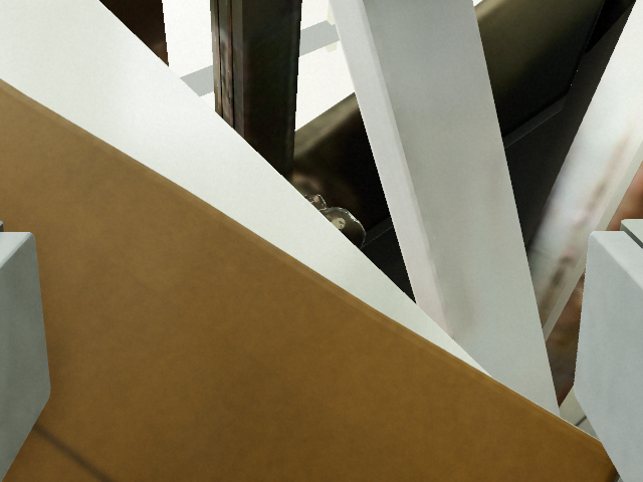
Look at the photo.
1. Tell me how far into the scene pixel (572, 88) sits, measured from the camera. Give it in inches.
Maybe 42.3 in.
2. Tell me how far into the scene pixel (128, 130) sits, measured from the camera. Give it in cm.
Around 22.0 cm.
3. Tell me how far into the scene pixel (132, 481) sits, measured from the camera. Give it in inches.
The camera is 4.4 in from pixel (132, 481).
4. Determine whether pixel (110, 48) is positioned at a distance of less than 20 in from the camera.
yes
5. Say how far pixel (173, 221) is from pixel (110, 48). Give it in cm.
Estimated: 11.6 cm.
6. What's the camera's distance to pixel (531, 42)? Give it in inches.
Somewhere near 38.9 in.
